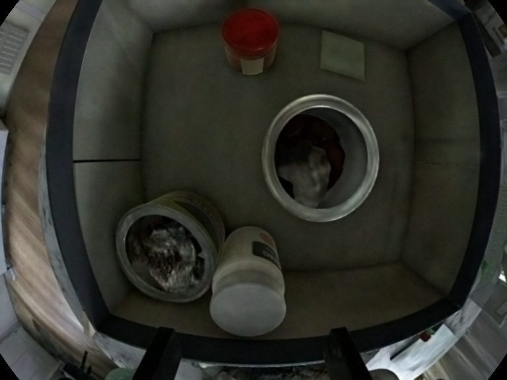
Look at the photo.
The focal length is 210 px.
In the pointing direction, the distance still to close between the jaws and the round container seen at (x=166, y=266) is 8 cm.
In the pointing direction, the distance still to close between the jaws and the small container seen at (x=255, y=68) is 11 cm.
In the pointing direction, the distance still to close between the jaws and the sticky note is 12 cm.
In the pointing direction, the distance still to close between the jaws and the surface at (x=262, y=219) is 12 cm.
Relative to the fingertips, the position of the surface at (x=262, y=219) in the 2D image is higher.
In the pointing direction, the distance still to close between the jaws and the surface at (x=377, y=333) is 2 cm.
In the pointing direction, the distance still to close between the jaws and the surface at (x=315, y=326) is 4 cm.
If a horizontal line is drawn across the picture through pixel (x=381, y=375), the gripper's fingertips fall above it.
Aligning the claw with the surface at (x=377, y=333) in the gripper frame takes 9 cm to the right and 4 cm down.
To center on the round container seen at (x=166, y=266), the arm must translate left.
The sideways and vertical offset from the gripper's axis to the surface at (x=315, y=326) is 5 cm to the right and 4 cm down.
